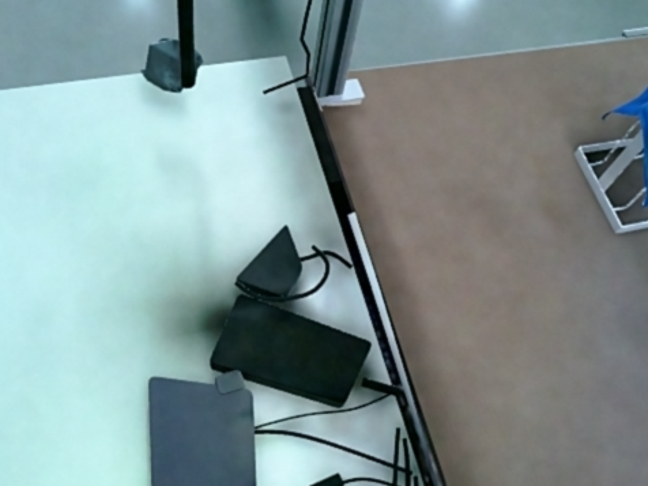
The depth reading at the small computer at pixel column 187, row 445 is 69 centimetres.
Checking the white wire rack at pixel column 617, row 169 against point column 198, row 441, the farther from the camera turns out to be the white wire rack at pixel column 617, row 169.
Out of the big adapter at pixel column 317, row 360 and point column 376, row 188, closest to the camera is the big adapter at pixel column 317, row 360.
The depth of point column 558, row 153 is 97 centimetres.
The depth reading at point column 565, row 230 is 91 centimetres.
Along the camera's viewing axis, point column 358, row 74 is 99 centimetres out.
